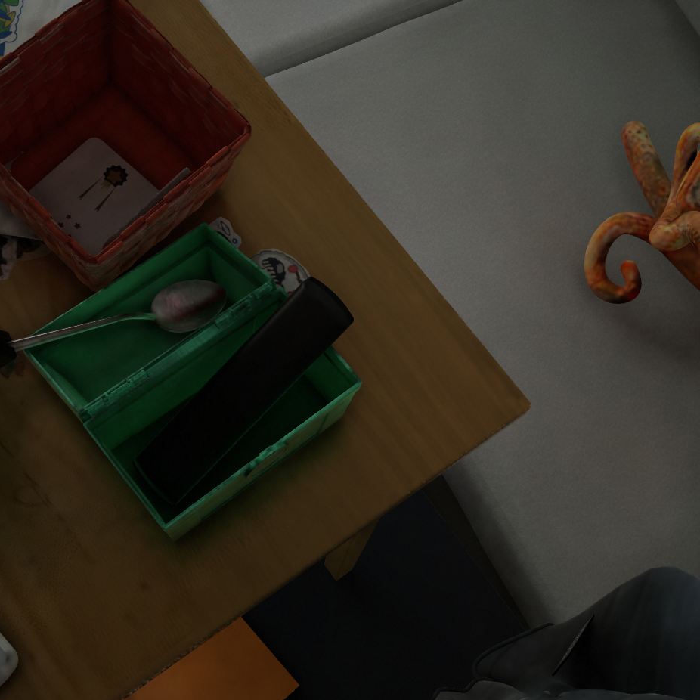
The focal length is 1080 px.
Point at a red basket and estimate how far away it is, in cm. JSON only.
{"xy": [94, 88], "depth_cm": 71.9}
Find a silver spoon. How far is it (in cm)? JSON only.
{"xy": [188, 311], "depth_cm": 67.6}
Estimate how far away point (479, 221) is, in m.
1.314
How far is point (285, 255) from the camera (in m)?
0.704
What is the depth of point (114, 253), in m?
0.608
